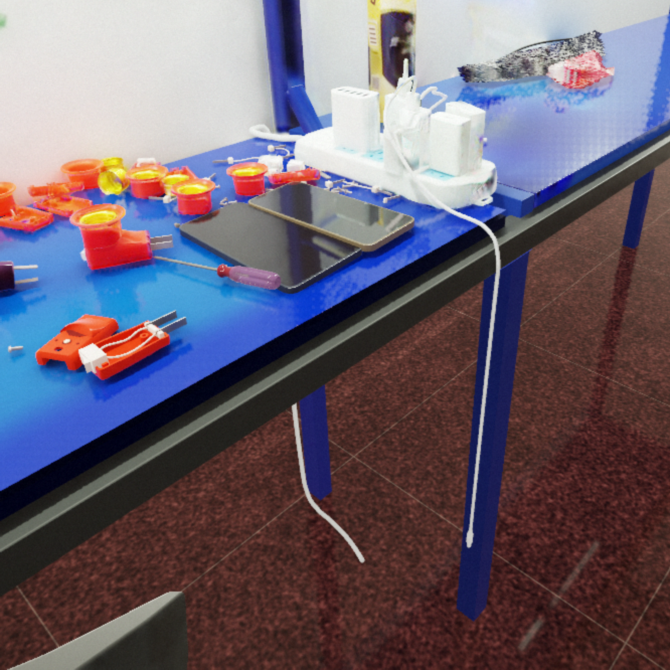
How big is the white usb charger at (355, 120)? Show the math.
Physical size ≈ 6.9 cm
Edges: (354, 87), (356, 149)
Apparent size = sqrt((356 - 354)^2 + (149 - 87)^2) = 62 px
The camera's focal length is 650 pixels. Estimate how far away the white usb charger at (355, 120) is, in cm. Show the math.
Distance from the camera = focal length * physical size / apparent size = 650 * 6.9 / 62 = 72.3 cm
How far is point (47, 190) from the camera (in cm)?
66.6
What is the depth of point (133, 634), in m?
0.090
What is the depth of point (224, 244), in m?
0.581
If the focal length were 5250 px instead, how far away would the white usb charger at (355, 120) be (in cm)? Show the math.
Distance from the camera = focal length * physical size / apparent size = 5250 * 6.9 / 62 = 584.3 cm
